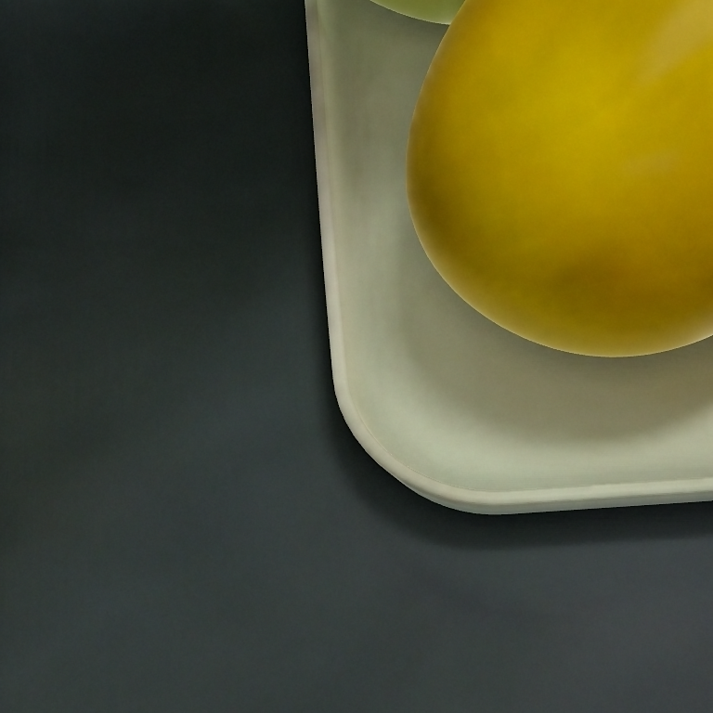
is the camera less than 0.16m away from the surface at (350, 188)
no

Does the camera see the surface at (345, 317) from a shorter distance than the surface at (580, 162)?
no

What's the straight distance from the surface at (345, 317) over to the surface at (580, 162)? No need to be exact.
approximately 0.07m

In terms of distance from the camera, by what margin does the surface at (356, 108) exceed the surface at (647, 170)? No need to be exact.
approximately 0.10m

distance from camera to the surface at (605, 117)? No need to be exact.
approximately 0.26m

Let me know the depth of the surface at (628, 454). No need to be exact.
approximately 0.31m

